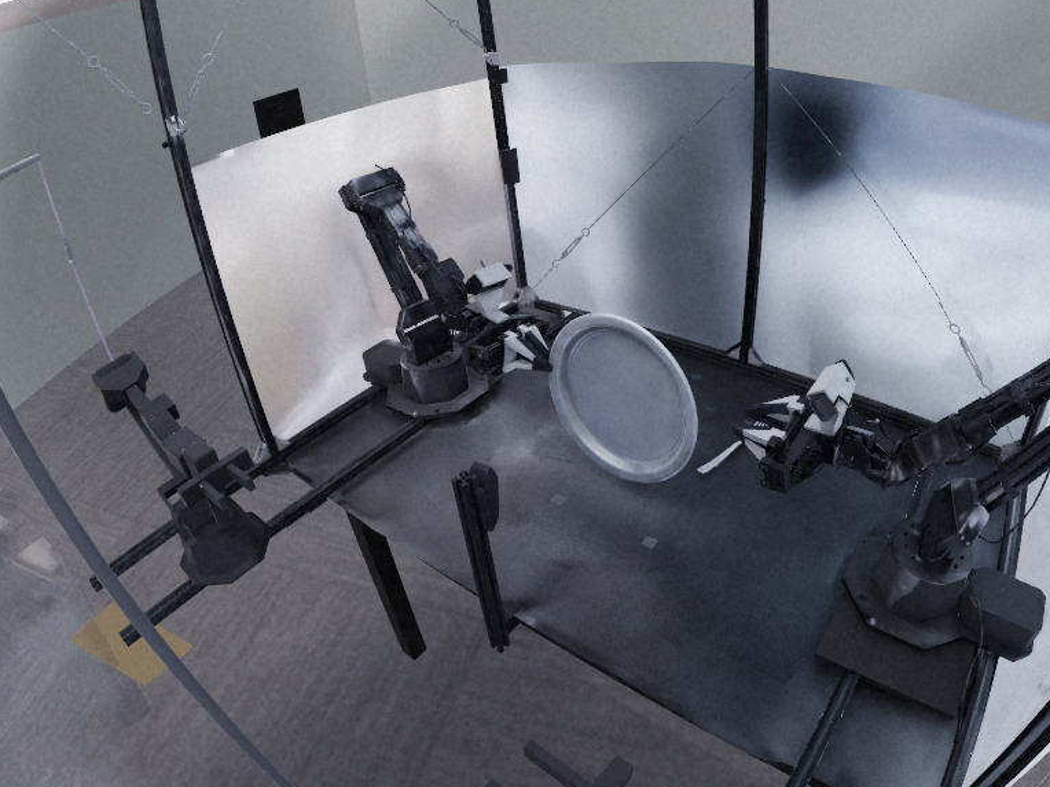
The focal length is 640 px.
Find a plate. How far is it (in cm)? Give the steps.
Position in the image: (598, 404)
Edge pixels: (582, 315), (664, 480)
Span in the image = √((664 − 582)² + (480 − 315)²) = 184 px
True span ≈ 26.2 cm
Distance = focal length × true span ÷ span in the image = 640 × 26.2 ÷ 184 = 91.1 cm
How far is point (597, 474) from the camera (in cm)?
104.7
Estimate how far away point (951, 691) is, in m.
0.623
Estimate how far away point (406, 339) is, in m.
1.143
